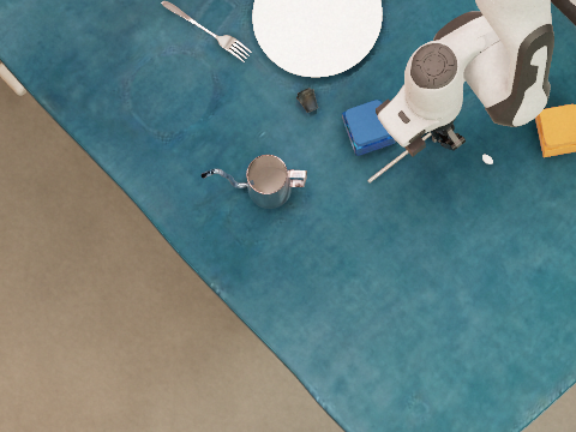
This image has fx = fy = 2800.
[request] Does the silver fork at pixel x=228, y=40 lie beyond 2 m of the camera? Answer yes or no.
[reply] yes
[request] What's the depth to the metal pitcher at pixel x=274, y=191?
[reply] It's roughly 4.42 m from the lens.
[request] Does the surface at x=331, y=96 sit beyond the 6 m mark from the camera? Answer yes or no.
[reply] no
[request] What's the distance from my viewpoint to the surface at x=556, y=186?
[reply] I'd say 4.40 m.
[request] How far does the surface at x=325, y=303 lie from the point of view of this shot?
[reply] Looks like 4.37 m.
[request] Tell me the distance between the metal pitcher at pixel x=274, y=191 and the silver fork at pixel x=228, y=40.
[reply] Roughly 0.26 m.
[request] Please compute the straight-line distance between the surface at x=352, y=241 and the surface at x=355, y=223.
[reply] roughly 0.03 m
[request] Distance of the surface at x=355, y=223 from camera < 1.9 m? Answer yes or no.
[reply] no
